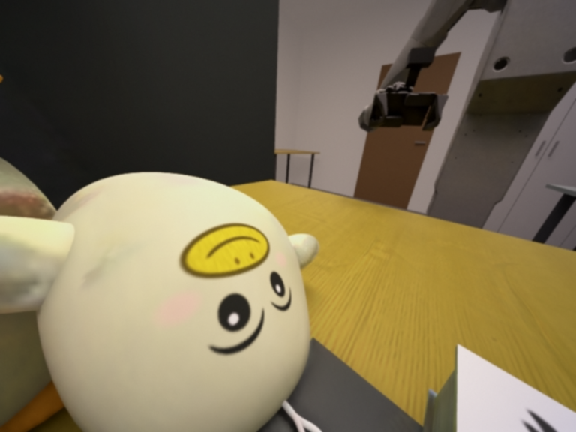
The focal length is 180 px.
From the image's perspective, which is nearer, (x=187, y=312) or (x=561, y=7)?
(x=187, y=312)

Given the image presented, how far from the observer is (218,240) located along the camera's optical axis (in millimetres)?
81

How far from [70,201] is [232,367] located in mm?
118

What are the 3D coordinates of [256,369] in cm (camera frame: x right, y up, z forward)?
(-1.1, -5.5, 6.3)

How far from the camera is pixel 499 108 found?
1.768ft

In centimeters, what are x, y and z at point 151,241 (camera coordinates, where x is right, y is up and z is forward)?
(-5.5, -1.0, 7.1)

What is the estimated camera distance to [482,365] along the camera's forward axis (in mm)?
66

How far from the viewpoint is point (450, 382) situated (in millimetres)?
72

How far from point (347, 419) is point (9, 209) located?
0.564 ft

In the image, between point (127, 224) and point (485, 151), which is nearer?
point (127, 224)

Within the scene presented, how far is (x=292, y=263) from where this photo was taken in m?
0.119

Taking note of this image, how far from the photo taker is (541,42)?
0.442m

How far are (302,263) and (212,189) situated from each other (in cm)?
9.4

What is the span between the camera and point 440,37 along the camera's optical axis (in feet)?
2.060

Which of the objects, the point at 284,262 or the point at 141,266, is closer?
the point at 141,266

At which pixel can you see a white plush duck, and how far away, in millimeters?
(142, 268), 65 millimeters

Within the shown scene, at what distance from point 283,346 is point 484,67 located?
86.2cm

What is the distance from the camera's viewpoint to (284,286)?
0.315 feet
